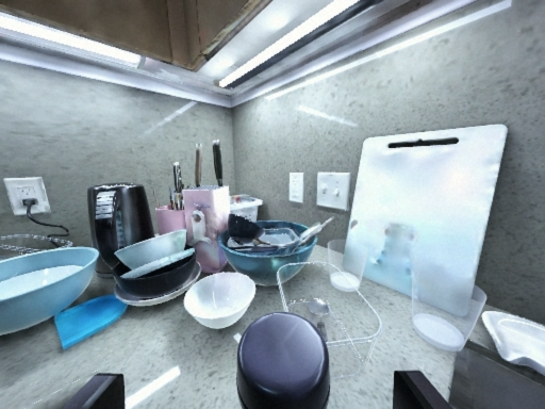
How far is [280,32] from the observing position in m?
0.508

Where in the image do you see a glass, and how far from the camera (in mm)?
(449, 329), 286 mm

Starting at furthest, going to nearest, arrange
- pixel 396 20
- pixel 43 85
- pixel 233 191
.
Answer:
pixel 233 191, pixel 43 85, pixel 396 20

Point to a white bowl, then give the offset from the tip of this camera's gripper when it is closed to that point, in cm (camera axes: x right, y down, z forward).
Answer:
(221, 297), offset (-10.3, 13.6, 32.7)

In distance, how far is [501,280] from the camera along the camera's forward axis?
376 mm

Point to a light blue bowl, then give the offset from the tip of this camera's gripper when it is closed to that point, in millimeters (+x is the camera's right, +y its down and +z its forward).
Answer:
(22, 310), offset (-402, 111, 234)

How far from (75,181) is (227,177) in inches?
22.69

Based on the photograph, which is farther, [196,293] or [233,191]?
[233,191]

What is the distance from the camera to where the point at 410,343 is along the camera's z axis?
312mm

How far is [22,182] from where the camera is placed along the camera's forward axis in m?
0.564

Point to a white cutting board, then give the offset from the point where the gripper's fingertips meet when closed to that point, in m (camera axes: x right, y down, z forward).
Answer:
(413, 210), offset (0.323, -0.048, 0.354)

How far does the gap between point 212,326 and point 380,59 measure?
692mm

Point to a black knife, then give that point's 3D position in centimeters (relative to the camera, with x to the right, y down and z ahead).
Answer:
[217, 149], at (-15.1, -15.1, 52.0)

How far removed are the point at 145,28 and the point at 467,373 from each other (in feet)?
3.347

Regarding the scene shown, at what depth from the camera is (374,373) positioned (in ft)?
0.881

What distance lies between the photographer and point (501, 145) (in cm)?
34.0

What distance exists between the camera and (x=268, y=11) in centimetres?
43.7

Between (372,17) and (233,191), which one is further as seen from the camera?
(233,191)

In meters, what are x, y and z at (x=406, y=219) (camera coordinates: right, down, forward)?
(0.308, 0.036, 0.435)

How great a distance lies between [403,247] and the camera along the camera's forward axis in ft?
1.424

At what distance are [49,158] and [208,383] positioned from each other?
0.804 metres

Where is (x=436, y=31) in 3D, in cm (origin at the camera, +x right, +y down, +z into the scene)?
(34.0, -35.8, 39.0)
